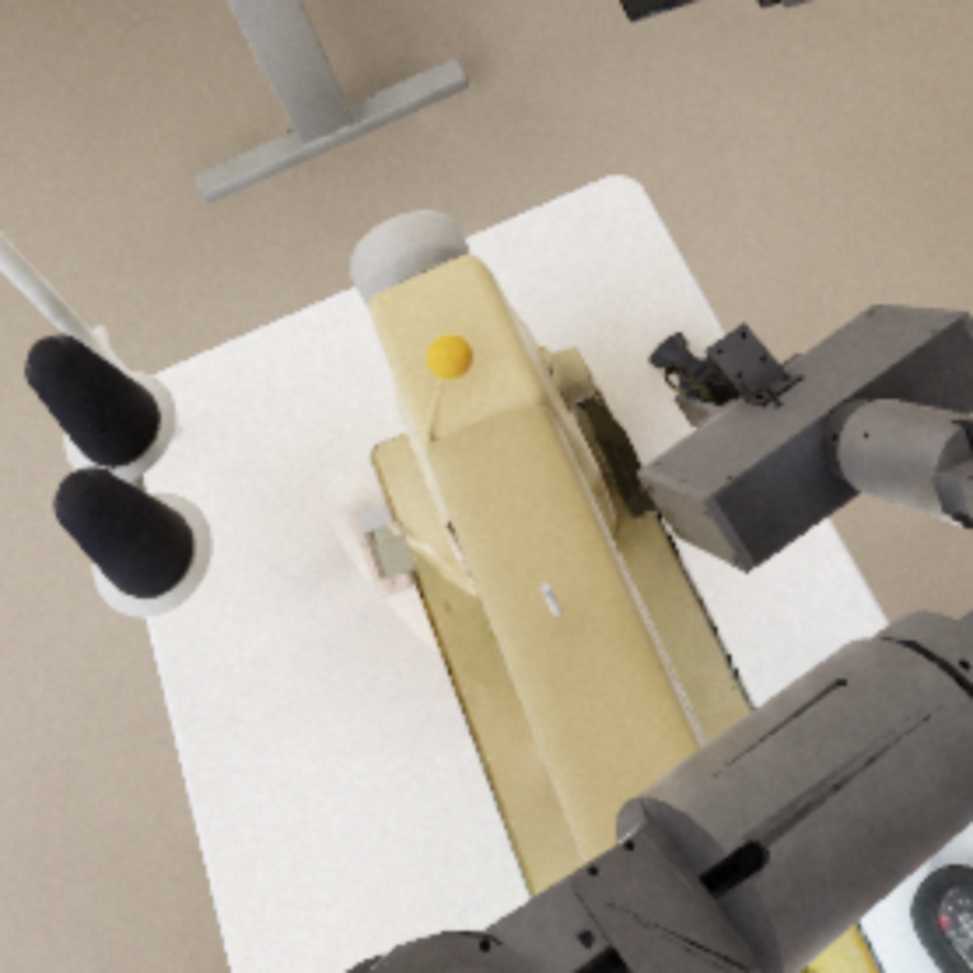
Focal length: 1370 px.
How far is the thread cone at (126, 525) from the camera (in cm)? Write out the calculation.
True size ≈ 5.6 cm
Edge pixels: (91, 561), (155, 497)
Size in the image = √((155 − 91)² + (561 − 497)²) = 91 px
Distance from the camera = focal length × true size / size in the image = 1370 × 5.6 / 91 = 84.3 cm
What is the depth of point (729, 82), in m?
1.958
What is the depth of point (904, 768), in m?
0.446
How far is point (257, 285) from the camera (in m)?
2.038
